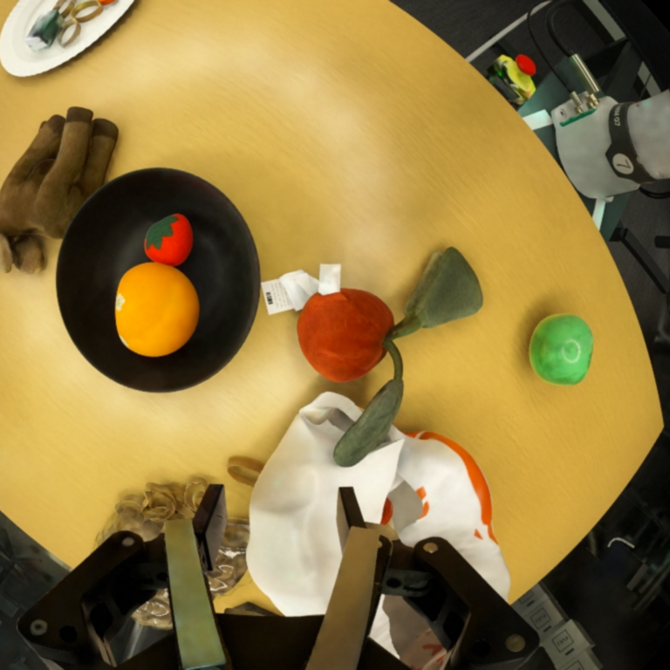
Question: After going 16 centimetres forward, am I still short of the green apple located at x=564, y=364? Yes or no?
Answer: no

Question: What advance is still needed to bring the fingertips level with the brown plush animal? Give it in cm.
Answer: about 9.3 centimetres

Question: How far is the orange located at x=147, y=317 from my fingertips? Give it in cm.
Answer: about 15.1 centimetres

Question: The toy strawberry closer than 11 centimetres to the fingertips? Yes or no?
Answer: no

Question: From where the fingers are now, what move reaches the spot at x=279, y=8? Give all three directions. Give it in cm.
Answer: 1.0 centimetres left, 41.0 centimetres up and 13.4 centimetres forward

Question: Relative to the TCP, is the brown plush animal off to the right? Yes or no?
Answer: no

Question: how far should the hand go to the side and up or down to be in front of the green apple located at x=564, y=364
Give it in cm.
Answer: 27.3 centimetres right and 3.6 centimetres up

